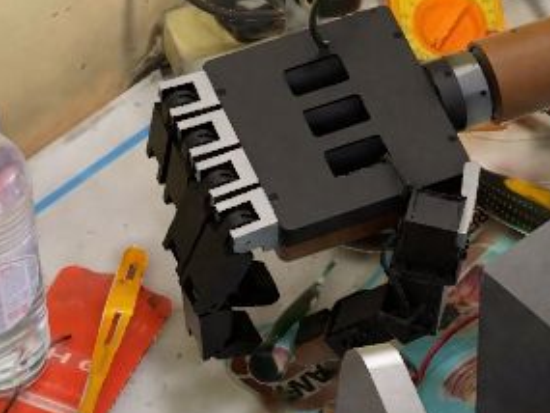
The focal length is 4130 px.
Q: Along the viewing direction, how far away is the spot at (410,89), in meters? Roughly is fine. Leave out the unit.
A: 2.4
Q: What depth does the camera see the spot at (543,70) at, in meters? Roughly is fine. Leave out the unit.
A: 2.4
Q: How far off is the spot at (354,199) from whoever took this picture, in meters? Roughly is fine. Leave out the unit.
A: 2.3
Q: Distance of the spot at (423,24) from camera < 5.6 metres?
A: Yes
Q: Check whether the distance from the camera to the spot at (99,381) is below 3.1 metres.
A: Yes
Q: If I'm looking through this camera, how far away is the spot at (271,361), in meters? Roughly is fine. Leave out the unit.
A: 2.4
Q: In three-dimensional space, how far apart are the spot at (99,381) and the spot at (423,24), in meters? Roughly is fine. Leave out the unit.
A: 0.3
Q: Let me know the depth of the spot at (236,342). Use meters. Roughly is fine. Leave out the unit.
A: 2.4
